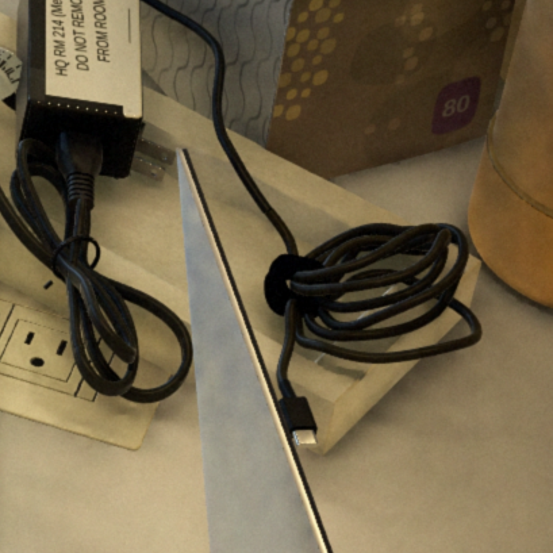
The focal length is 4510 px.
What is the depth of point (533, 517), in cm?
167.4
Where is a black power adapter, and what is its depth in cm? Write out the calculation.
Location: (103, 80)
Endpoints: (16, 94), (143, 94)
Apparent size = 143 − 16 = 127 px
True size ≈ 5.1 cm
Depth = focal length × true size / apparent size = 4510 × 5.1 / 127 = 181.1 cm
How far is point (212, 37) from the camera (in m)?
1.779
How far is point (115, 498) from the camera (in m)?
1.656
